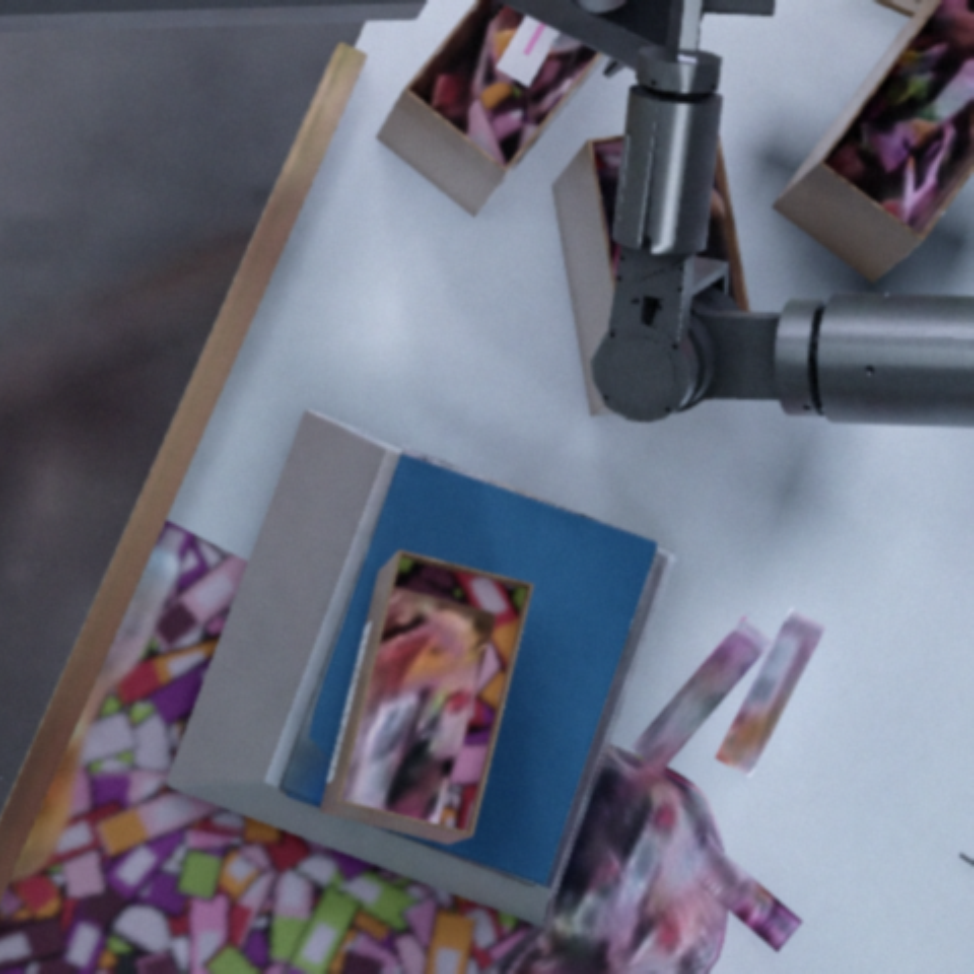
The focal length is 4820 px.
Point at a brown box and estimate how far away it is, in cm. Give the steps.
Location: (410, 694)
Endpoints: (394, 831), (459, 564)
Size in the image = sqrt((459 - 394)**2 + (831 - 564)**2) = 275 px
Actual size ~ 21.1 cm
Depth = focal length * actual size / size in the image = 4820 * 21.1 / 275 = 369.8 cm
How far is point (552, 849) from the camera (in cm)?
380.6
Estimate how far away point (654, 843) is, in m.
3.914
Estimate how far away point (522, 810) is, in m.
3.807
